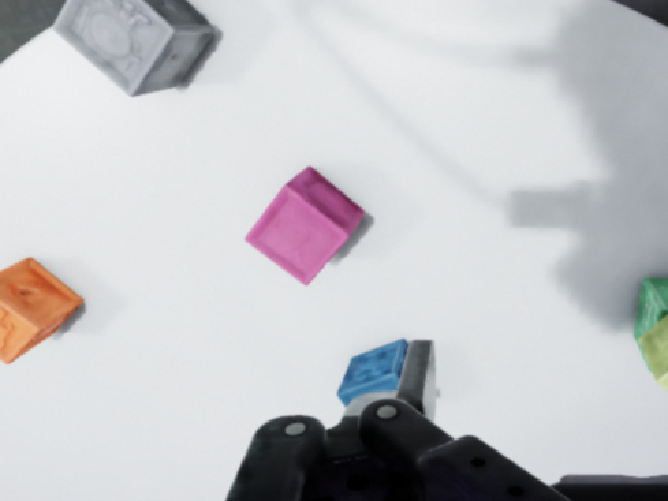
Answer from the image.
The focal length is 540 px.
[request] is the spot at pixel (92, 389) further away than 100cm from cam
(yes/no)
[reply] no
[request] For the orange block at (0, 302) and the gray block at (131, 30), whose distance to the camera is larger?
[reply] the orange block
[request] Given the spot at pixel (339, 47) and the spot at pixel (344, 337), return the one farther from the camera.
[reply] the spot at pixel (344, 337)
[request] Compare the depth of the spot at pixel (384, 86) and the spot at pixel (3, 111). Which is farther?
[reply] the spot at pixel (3, 111)
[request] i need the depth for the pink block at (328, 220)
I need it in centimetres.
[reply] approximately 37.7cm
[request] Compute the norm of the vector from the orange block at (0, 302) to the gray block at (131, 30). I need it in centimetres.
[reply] approximately 24.2cm
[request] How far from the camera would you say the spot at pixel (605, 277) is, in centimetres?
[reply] approximately 38.7cm
